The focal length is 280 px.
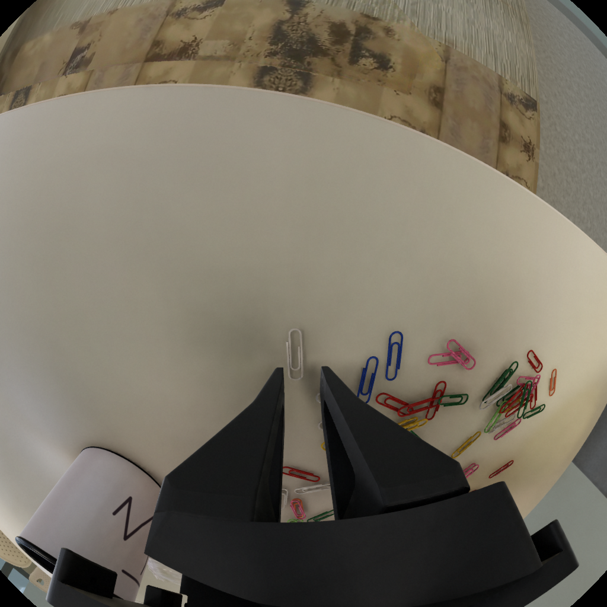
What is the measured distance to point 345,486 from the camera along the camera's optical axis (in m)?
0.084

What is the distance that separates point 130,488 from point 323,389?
0.495 ft

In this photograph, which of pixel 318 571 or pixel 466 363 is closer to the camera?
pixel 318 571

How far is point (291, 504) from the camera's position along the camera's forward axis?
0.155 metres

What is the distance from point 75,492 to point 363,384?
0.614 feet

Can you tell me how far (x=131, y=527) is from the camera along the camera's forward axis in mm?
108

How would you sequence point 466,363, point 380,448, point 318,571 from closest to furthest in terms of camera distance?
point 318,571 < point 380,448 < point 466,363

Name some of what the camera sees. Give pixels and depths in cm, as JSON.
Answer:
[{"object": "white paper clip", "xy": [288, 347], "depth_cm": 12.7}]

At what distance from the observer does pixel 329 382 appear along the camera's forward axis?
96 mm

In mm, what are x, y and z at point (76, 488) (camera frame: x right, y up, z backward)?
(-140, -114, -103)

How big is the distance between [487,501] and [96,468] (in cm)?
20.7

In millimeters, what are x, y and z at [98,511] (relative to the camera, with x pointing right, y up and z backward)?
(-120, -122, -98)

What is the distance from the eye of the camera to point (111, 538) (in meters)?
0.090

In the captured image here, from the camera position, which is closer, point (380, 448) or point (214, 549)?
point (214, 549)

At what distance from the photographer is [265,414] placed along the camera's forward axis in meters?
0.072

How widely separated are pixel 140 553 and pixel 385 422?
0.178 m

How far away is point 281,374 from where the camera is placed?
10.4 centimetres

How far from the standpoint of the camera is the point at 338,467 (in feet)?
0.291
